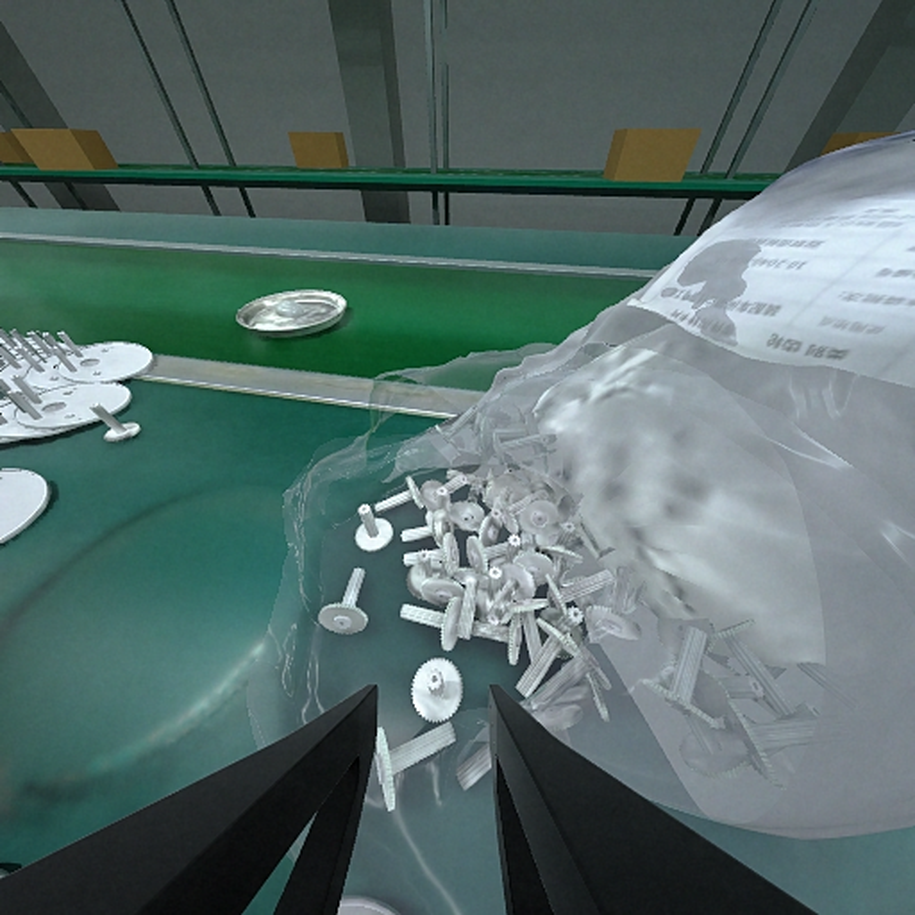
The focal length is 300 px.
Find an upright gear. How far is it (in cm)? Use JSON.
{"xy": [435, 703], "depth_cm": 11.8}
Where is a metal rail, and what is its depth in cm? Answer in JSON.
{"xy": [211, 372], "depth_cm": 29.0}
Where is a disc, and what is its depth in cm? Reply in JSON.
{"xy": [43, 376], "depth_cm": 26.6}
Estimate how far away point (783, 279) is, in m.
0.09
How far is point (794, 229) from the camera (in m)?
0.09
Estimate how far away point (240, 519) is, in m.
0.18
